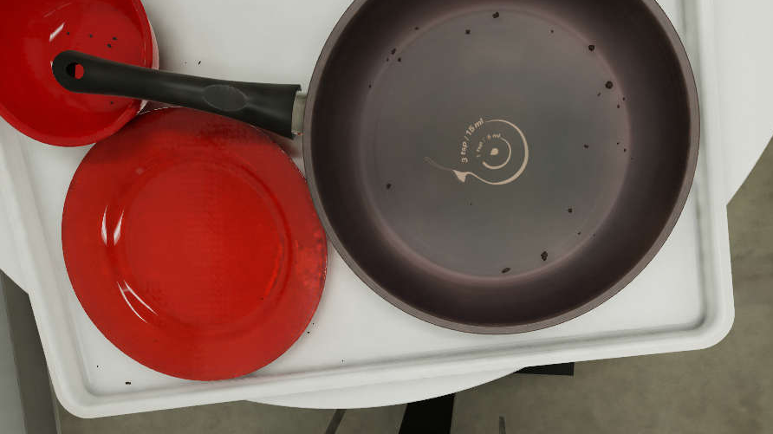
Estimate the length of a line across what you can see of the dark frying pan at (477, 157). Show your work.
Real span ≈ 27.1 cm
Opposite edges: (352, 2), (447, 329)
Span in pixels = √((447 − 352)² + (329 − 2)²) = 341 px
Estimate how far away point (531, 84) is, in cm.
43.5
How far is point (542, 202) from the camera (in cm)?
45.0
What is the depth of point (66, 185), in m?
0.492
